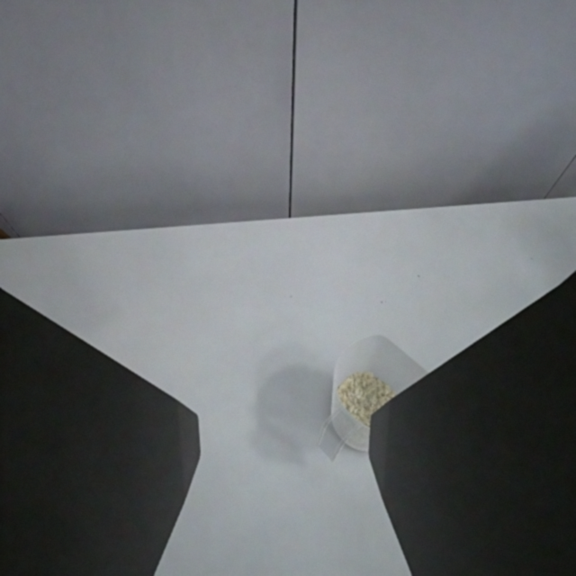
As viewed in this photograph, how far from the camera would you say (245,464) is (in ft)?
0.911

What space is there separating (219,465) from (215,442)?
18 mm

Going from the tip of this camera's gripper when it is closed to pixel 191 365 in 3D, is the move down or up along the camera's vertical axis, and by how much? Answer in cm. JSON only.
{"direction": "down", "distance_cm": 3.6}

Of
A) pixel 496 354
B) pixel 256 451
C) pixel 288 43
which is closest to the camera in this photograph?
pixel 496 354

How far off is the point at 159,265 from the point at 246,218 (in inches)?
6.82

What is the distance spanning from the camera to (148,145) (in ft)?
1.397

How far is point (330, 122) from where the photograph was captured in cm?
42.4

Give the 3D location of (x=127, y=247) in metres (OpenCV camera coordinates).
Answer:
(-0.187, -0.047, 0.414)

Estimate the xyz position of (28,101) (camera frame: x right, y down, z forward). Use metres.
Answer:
(-0.274, -0.197, 0.375)

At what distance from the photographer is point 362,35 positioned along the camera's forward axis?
1.164 feet

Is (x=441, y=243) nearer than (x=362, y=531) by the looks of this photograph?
No

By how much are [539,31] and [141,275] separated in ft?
1.602

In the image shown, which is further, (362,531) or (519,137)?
(519,137)

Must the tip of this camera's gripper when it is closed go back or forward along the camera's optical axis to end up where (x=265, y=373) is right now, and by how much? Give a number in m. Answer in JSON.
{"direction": "forward", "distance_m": 0.236}

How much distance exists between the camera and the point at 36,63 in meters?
0.349

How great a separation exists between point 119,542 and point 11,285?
42.8 cm

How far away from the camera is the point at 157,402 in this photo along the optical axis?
6.1cm

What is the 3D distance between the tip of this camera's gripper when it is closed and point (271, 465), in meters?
0.217

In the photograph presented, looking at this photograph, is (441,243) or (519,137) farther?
(519,137)

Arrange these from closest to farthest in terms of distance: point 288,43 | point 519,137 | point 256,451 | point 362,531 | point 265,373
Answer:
point 362,531 < point 256,451 < point 265,373 < point 288,43 < point 519,137

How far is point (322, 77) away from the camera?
38.3 centimetres

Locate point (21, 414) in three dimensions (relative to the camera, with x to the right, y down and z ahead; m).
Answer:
(-0.024, 0.011, 0.032)

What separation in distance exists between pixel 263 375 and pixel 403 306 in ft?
0.532

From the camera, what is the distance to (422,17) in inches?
13.67

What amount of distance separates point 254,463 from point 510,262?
354 millimetres

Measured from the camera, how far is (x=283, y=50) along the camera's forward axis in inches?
14.14

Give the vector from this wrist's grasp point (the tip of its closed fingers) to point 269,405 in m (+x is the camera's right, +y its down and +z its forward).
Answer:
(-0.015, 0.065, 0.219)
